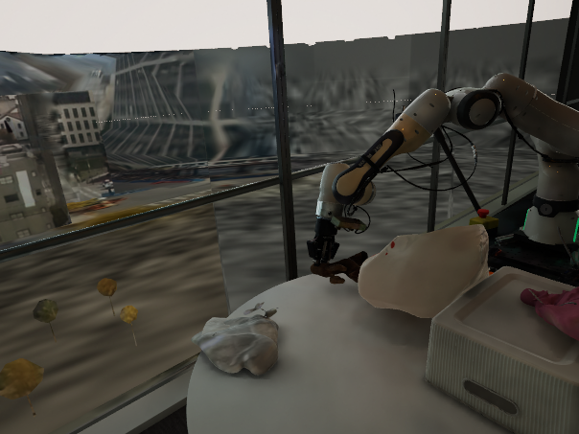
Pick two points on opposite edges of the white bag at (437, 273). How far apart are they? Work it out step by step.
Physical span: about 31.8 cm
Opposite edges: (358, 286), (487, 265)
Span in pixels = sqrt((487 - 358)^2 + (286 - 265)^2) = 131 px
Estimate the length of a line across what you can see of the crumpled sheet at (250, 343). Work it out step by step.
Physical span: about 18.9 cm
Opposite edges: (203, 351), (276, 340)
Span in pixels = sqrt((276 - 203)^2 + (351 - 340)^2) = 74 px
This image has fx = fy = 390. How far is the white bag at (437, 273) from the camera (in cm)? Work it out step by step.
Depth = focal length * physical span / span in pixels = 390 * 31.8 / 131 = 94.7 cm
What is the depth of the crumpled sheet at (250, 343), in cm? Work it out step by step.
Depth = focal length * physical span / span in pixels = 390 * 18.9 / 74 = 99.6 cm
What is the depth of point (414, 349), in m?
0.97
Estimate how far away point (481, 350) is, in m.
0.74
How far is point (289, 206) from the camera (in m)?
2.03
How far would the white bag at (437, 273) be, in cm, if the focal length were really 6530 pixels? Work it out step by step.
Depth = focal length * physical span / span in pixels = 6530 * 31.8 / 131 = 1585.1 cm
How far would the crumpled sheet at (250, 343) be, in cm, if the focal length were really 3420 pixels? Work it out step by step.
Depth = focal length * physical span / span in pixels = 3420 * 18.9 / 74 = 873.5 cm
